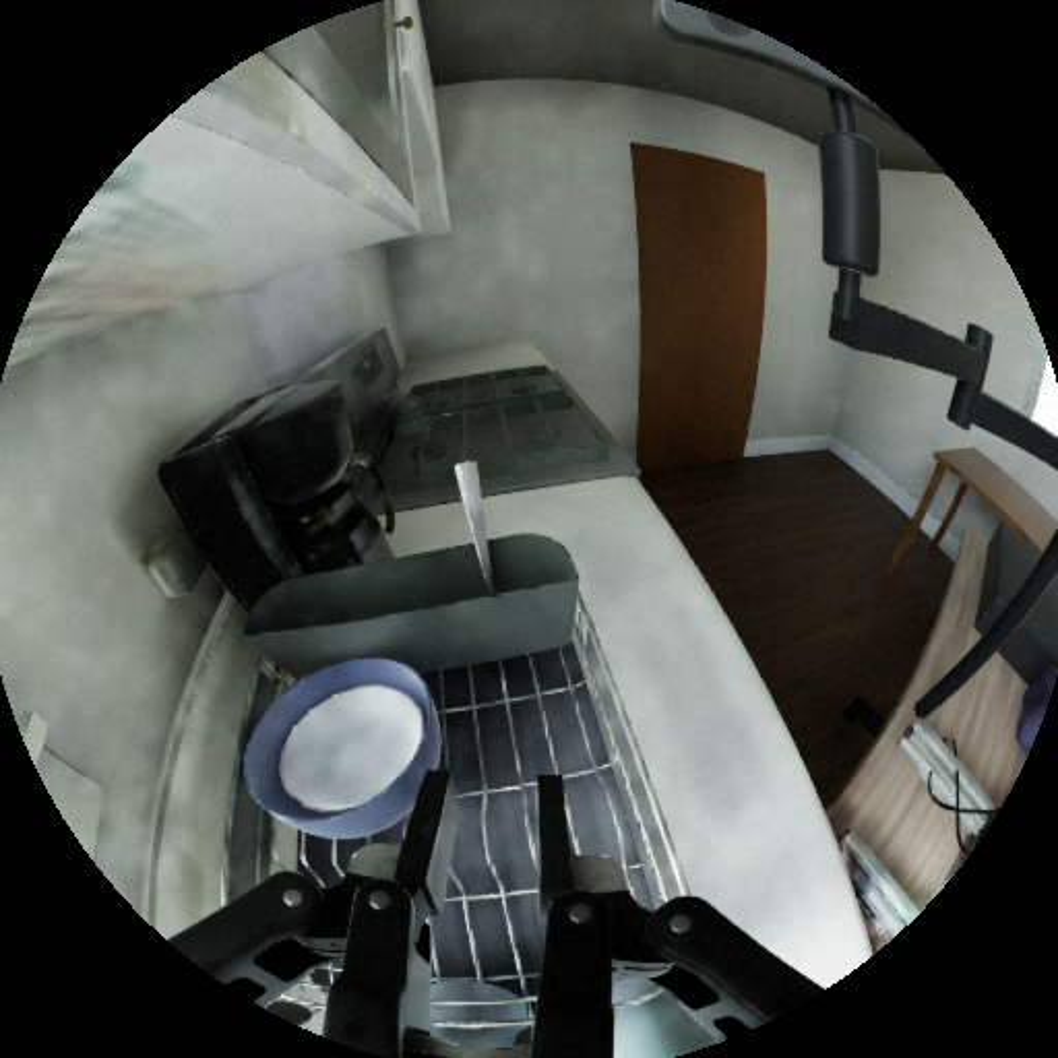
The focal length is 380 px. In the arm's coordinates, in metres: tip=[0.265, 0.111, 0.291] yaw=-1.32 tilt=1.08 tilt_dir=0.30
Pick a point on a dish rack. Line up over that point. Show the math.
Dish rack: at (633, 775)
Where the gripper would land: (543, 842)
Offset right in the picture: about 0.070 m
Offset up in the picture: about 0.042 m
Picture right, in the arm's axes = (cos(yaw), sin(yaw)) = (cos(-1.32), sin(-1.32)) = (0.248, -0.969)
Picture up, in the arm's axes = (-sin(yaw), cos(yaw)) = (0.969, 0.248)
Move = offset right * picture right + offset up * picture up = 0.070 * (0.248, -0.969) + 0.042 * (0.969, 0.248) = (0.058, -0.057) m
New position = tip + move = (0.265, 0.111) + (0.058, -0.057) = (0.323, 0.054) m
Distance to move = sqrt(0.058^2 + (-0.057)^2) = 0.081 m
Lined up before moving (within 0.02 m)? 0.081 >= 0.02, so no
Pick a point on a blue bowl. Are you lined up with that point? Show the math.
Blue bowl: at (286, 713)
Where the gripper would land: (543, 842)
Offset right in the picture: about -0.225 m
Offset up in the picture: about 0.077 m
Picture right, in the arm's axes = (cos(yaw), sin(yaw)) = (cos(-1.32), sin(-1.32)) = (0.248, -0.969)
Picture up, in the arm's axes = (-sin(yaw), cos(yaw)) = (0.969, 0.248)
Move = offset right * picture right + offset up * picture up = -0.225 * (0.248, -0.969) + 0.077 * (0.969, 0.248) = (0.019, 0.237) m
New position = tip + move = (0.265, 0.111) + (0.019, 0.237) = (0.284, 0.348) m
Distance to move = sqrt(0.019^2 + 0.237^2) = 0.238 m
Lined up (within 0.02 m)? 0.238 >= 0.02, so no
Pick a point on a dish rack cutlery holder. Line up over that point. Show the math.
Dish rack cutlery holder: at (540, 600)
Where the gripper would land: (543, 842)
Offset right in the picture: about 0.008 m
Offset up in the picture: about 0.175 m
Picture right, in the arm's axes = (cos(yaw), sin(yaw)) = (cos(-1.32), sin(-1.32)) = (0.248, -0.969)
Picture up, in the arm's axes = (-sin(yaw), cos(yaw)) = (0.969, 0.248)
Move = offset right * picture right + offset up * picture up = 0.008 * (0.248, -0.969) + 0.175 * (0.969, 0.248) = (0.172, 0.036) m
New position = tip + move = (0.265, 0.111) + (0.172, 0.036) = (0.437, 0.147) m
Distance to move = sqrt(0.172^2 + 0.036^2) = 0.176 m
Lined up before moving (within 0.02 m)? 0.176 >= 0.02, so no
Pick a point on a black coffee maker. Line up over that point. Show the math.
Black coffee maker: at (310, 430)
Where the gripper would land: (543, 842)
Offset right in the picture: about -0.185 m
Offset up in the picture: about 0.260 m
Picture right, in the arm's axes = (cos(yaw), sin(yaw)) = (cos(-1.32), sin(-1.32)) = (0.248, -0.969)
Picture up, in the arm's axes = (-sin(yaw), cos(yaw)) = (0.969, 0.248)
Move = offset right * picture right + offset up * picture up = -0.185 * (0.248, -0.969) + 0.260 * (0.969, 0.248) = (0.206, 0.244) m
New position = tip + move = (0.265, 0.111) + (0.206, 0.244) = (0.471, 0.355) m
Distance to move = sqrt(0.206^2 + 0.244^2) = 0.319 m
Lined up before moving (within 0.02 m)? 0.319 >= 0.02, so no
